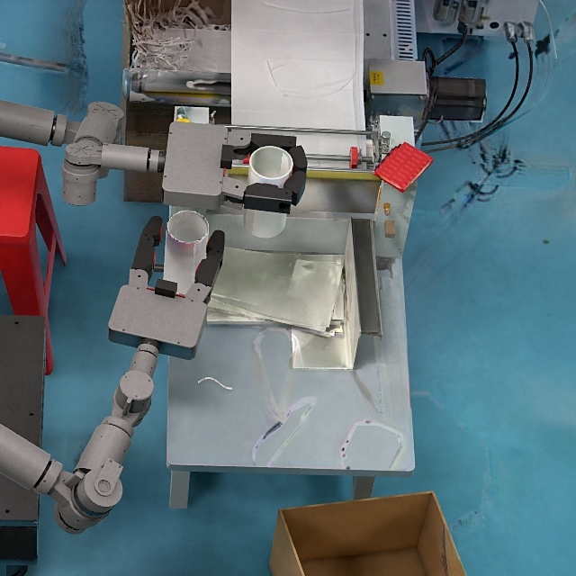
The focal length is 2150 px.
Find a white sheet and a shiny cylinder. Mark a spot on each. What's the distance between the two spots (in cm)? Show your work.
White sheet: pixel (242, 272), depth: about 454.1 cm
Shiny cylinder: pixel (178, 84), depth: about 493.8 cm
Difference in the image plane: about 46.1 cm
Depth difference = 493.8 - 454.1 = 39.7 cm
Distance = sqrt(difference in the image plane^2 + depth difference^2) = sqrt(46.1^2 + 39.7^2) = 60.8 cm
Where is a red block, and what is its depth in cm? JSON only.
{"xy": [401, 162], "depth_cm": 444.3}
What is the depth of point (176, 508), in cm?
487.1
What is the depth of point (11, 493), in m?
4.398
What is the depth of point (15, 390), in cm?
455.1
